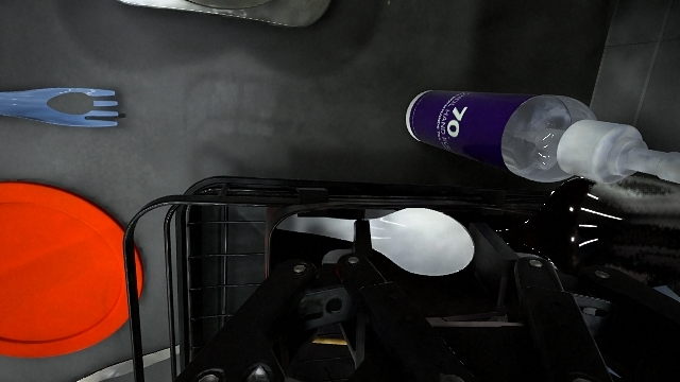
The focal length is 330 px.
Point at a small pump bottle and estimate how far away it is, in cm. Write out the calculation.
Location: (515, 125)
Endpoints: (485, 164), (509, 93)
Size in the image = √((509 − 485)² + (164 − 93)²) = 75 px
Physical size ≈ 4.4 cm
Depth = focal length × physical size ÷ size in the image = 330 × 4.4 ÷ 75 = 19.4 cm
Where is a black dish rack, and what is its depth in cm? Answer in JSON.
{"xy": [213, 200], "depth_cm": 16.3}
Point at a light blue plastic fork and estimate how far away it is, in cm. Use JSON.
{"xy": [14, 107], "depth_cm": 23.1}
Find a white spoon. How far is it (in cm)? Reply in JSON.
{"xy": [404, 231], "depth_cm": 17.8}
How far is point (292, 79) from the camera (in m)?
0.272
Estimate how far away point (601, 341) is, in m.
0.110
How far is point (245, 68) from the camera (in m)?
0.261
